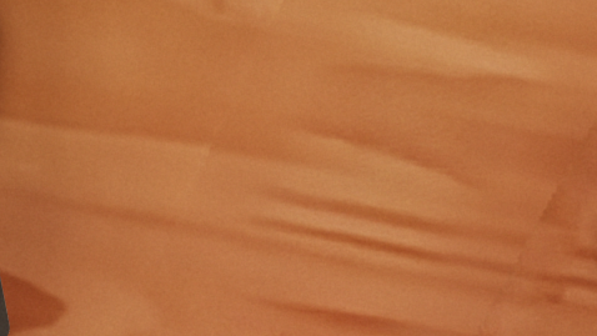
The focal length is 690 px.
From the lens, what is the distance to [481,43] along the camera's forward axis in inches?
7.63

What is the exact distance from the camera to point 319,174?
20.2 centimetres

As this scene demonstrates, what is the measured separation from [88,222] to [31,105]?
0.124 feet

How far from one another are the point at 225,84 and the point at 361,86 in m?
0.039

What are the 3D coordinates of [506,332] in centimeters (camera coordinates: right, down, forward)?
(6.3, 5.0, 20.6)

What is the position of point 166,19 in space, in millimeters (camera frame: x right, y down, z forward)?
(-38, -43, 198)

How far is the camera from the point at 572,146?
197mm

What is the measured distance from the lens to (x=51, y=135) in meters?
0.205

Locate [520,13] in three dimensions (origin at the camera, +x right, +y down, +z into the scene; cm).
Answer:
(6.4, -4.5, 19.2)

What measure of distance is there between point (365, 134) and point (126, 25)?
75mm

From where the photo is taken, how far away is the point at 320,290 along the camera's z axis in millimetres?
207

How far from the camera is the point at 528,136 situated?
197mm

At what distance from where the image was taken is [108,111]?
0.666ft

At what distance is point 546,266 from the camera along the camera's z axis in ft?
0.663

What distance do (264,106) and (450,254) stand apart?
0.230 ft

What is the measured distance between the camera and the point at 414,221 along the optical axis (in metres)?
0.203

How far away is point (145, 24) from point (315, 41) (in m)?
0.049

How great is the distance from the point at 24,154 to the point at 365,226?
0.334ft
